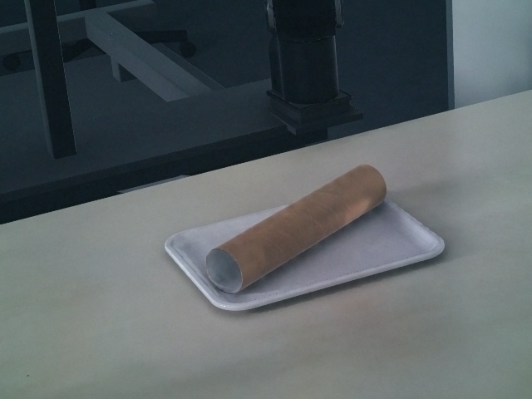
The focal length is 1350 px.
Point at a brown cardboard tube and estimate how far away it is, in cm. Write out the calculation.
Position in the image: (250, 261)
Edge pixels: (284, 207), (308, 248)
Span in pixels = √((308 − 284)² + (248 − 207)²) = 48 px
Actual span ≈ 4.9 cm
Depth = focal length × actual span / span in pixels = 1350 × 4.9 / 48 = 137.8 cm
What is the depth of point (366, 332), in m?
1.29
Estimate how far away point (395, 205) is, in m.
1.51
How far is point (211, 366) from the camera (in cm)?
125.4
